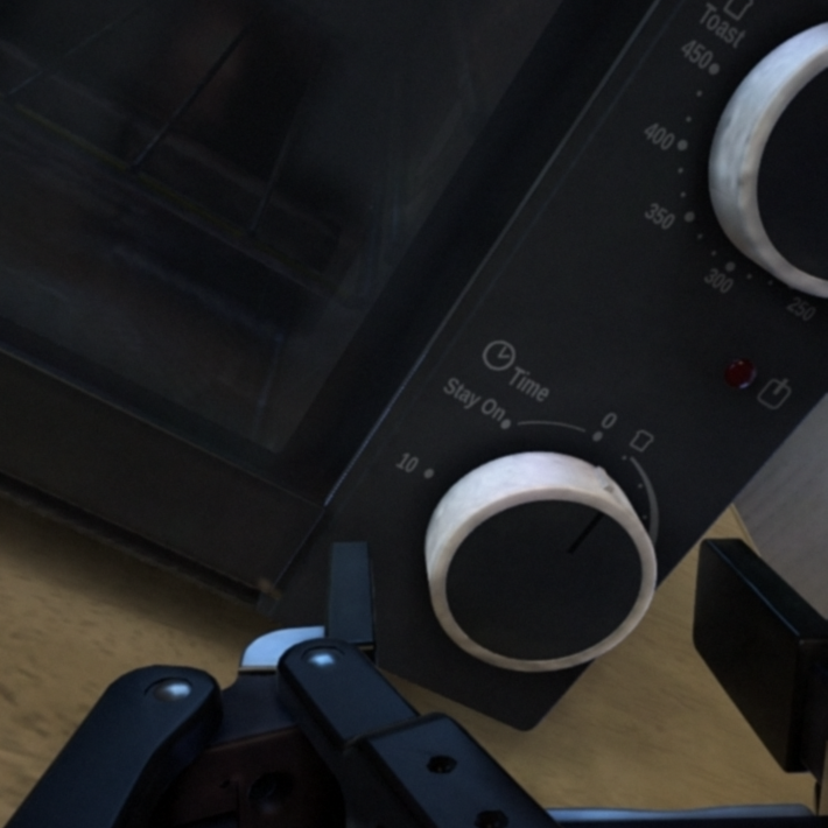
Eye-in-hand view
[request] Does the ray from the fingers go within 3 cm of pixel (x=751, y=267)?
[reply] no
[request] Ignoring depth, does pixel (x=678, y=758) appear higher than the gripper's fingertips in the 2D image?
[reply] no
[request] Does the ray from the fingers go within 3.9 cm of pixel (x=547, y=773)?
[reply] no
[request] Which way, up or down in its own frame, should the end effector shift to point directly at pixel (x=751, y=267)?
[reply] up
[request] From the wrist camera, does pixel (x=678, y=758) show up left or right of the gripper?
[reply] right
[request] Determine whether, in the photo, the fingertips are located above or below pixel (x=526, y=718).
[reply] above
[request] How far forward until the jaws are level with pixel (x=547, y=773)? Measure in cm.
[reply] 5.1 cm
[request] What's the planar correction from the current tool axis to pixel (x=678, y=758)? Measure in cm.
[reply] right 6.4 cm, down 9.8 cm
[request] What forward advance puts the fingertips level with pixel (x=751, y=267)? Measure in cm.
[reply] 0.8 cm
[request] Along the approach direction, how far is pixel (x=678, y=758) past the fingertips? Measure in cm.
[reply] 8.0 cm
